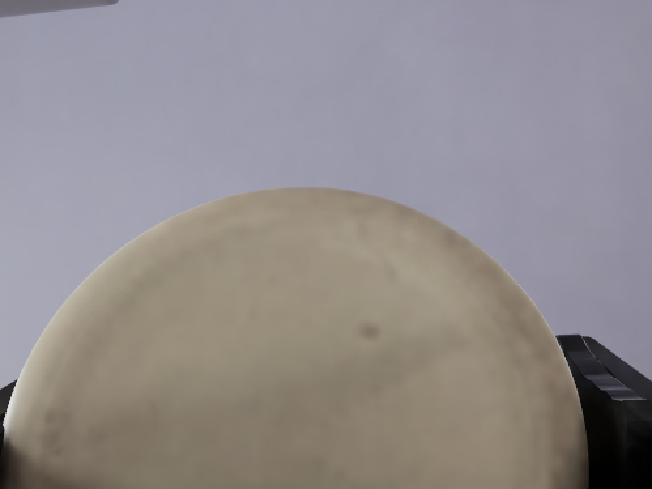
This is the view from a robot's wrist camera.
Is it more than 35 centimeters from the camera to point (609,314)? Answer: Yes
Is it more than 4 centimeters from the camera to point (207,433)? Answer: Yes
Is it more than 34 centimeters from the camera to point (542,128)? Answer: Yes
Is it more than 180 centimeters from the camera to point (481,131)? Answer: No
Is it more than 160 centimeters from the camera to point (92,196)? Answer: No
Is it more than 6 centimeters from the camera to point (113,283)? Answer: Yes
